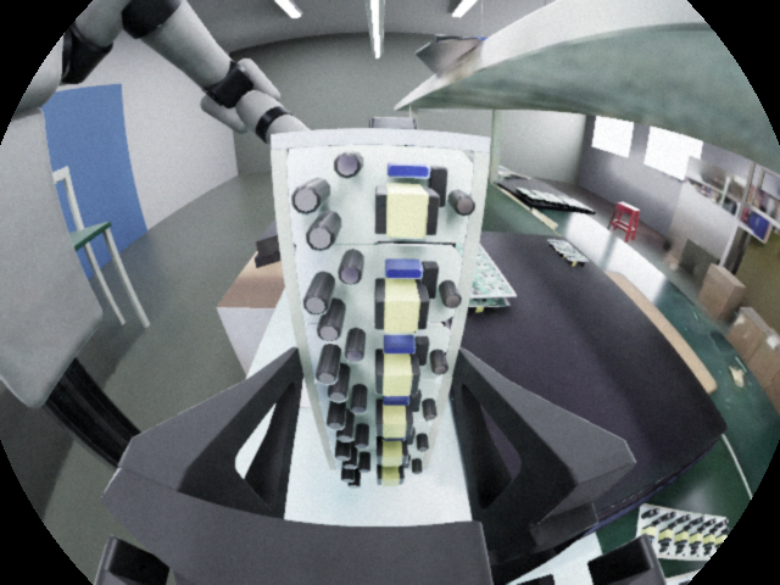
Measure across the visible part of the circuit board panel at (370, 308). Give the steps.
True span ≈ 6.3 cm
Edges: (289, 308), (467, 308)
Apparent span = 467 − 289 = 178 px
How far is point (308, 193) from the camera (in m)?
0.064
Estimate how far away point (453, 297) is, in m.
0.087
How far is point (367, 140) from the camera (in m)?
0.072
